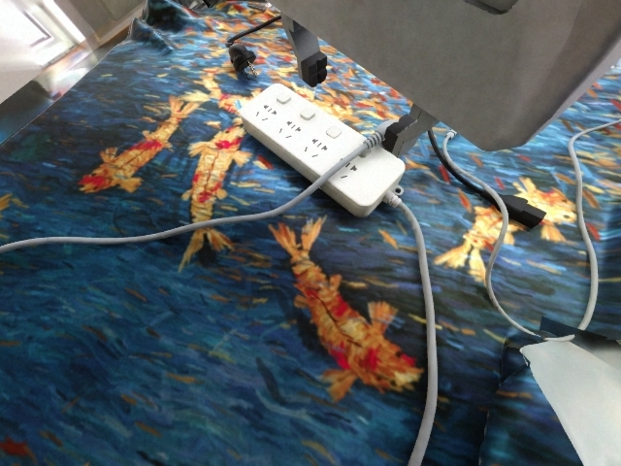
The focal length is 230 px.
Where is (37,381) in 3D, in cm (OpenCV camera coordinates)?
(-25.4, 13.8, 21.3)

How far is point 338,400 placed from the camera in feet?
0.629

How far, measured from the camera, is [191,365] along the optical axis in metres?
0.209

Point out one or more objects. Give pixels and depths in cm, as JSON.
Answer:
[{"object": "white power strip", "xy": [324, 134], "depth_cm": 26.3}, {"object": "black power cable", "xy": [456, 175], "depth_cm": 25.4}]

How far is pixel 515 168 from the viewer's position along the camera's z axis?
262 millimetres

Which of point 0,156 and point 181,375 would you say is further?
point 0,156

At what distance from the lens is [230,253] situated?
24.7 cm

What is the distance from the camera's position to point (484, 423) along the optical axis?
18.0 centimetres

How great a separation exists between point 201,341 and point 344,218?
7.38 inches

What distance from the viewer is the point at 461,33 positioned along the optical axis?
7.5 centimetres

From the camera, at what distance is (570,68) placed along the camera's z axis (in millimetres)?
58

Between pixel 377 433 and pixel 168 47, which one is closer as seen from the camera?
pixel 377 433

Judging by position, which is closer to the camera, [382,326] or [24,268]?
[382,326]

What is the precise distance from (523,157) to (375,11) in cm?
28.1

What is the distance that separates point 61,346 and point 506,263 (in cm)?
44.2

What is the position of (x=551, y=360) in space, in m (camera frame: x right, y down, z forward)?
(0.187, 0.099, 0.177)

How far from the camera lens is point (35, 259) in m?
0.259

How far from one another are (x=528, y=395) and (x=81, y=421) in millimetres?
348
